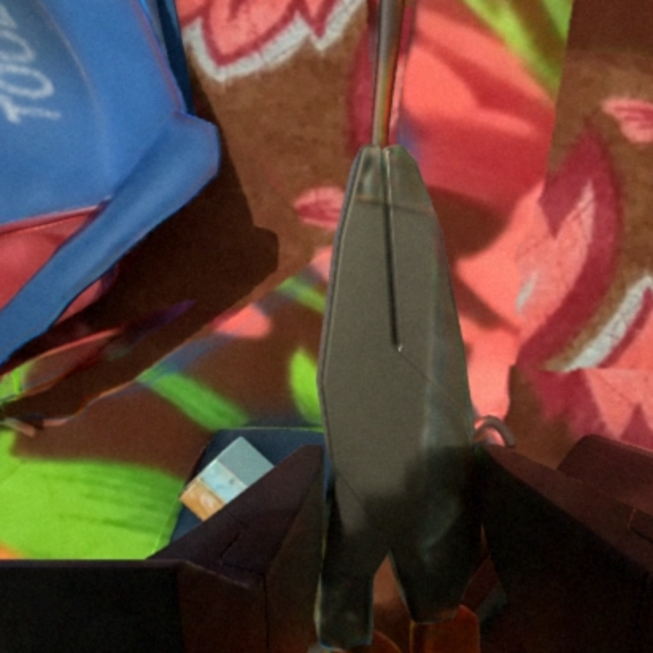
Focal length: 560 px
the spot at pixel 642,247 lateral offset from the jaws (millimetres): 120 to the right
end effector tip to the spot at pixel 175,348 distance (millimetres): 147
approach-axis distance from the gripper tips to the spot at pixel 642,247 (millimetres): 146
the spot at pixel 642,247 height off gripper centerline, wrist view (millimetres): 28 up
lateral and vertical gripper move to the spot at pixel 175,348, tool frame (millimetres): 78 to the left; 12 down
